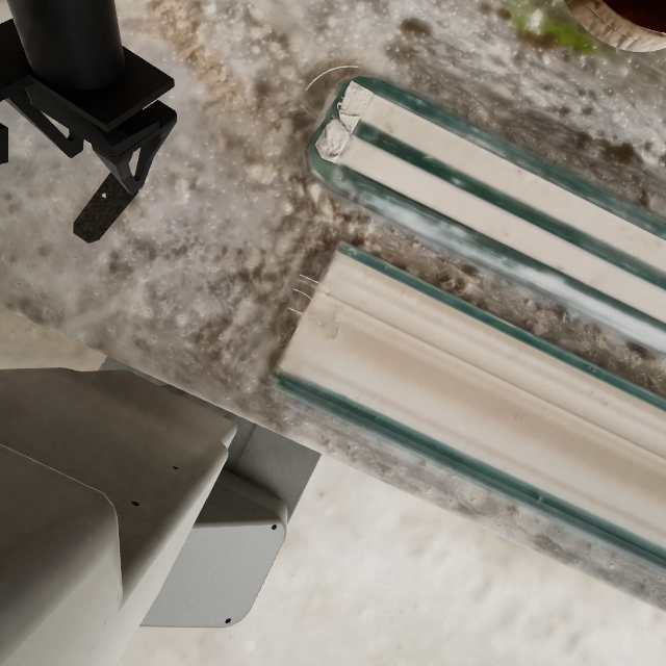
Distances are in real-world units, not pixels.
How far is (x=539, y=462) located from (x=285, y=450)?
23.91 inches

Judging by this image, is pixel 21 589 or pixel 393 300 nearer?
pixel 21 589

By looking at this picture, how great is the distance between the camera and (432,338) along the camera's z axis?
415 millimetres

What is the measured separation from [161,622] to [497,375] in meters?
0.678

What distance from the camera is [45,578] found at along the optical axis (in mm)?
67

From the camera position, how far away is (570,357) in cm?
42.5

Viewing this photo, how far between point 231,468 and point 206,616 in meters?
0.263

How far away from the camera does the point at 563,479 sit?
16.31 inches

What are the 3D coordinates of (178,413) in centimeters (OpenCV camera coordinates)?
(-16.2, 8.4, 45.4)

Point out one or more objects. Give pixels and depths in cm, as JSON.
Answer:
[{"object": "wide molding strip", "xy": [501, 417], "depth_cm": 41.8}, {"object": "flat black plate", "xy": [85, 228], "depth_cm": 40.3}, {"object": "long narrow strip", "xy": [562, 242], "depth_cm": 43.4}]

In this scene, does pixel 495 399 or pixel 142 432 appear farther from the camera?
pixel 495 399

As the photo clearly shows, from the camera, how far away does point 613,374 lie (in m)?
0.439

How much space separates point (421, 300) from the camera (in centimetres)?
41.3

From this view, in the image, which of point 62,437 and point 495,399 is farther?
point 495,399

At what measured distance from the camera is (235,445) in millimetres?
922

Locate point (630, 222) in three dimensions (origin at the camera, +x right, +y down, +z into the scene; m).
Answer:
(0.304, -0.113, 0.445)

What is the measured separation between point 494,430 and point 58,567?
40.1 cm

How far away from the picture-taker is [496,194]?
434mm
